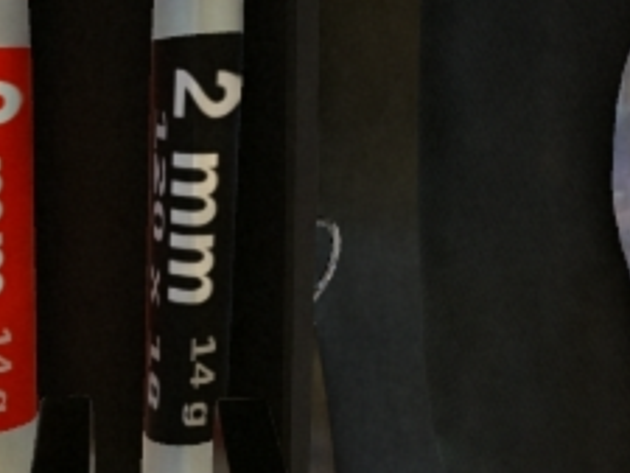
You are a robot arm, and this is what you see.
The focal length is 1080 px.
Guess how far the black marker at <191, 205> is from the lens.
Estimated at 16.9 cm.
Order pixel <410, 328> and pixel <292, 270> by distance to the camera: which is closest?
Pixel <292, 270> is closer.
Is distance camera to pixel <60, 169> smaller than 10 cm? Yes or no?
No
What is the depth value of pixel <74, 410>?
I'd estimate 14.0 cm.
